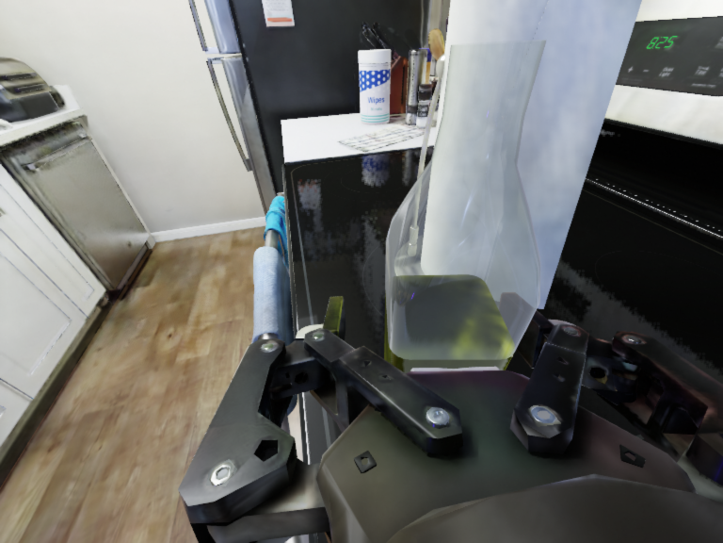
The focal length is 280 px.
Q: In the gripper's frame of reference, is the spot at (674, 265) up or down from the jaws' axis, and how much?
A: 0.041 m down
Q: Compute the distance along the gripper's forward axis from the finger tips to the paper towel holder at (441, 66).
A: 0.115 m
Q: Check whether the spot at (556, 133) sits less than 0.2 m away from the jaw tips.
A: yes
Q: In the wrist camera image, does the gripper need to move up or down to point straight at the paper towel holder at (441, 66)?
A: up
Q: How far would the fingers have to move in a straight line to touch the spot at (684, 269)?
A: 0.412 m
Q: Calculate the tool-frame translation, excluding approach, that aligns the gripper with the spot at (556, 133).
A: 0.105 m to the right and 0.098 m up
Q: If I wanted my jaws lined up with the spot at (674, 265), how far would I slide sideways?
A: 0.362 m to the right
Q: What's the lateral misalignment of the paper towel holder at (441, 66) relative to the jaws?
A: 0.029 m to the right
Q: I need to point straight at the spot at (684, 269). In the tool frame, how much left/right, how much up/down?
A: 0.368 m to the right and 0.043 m down
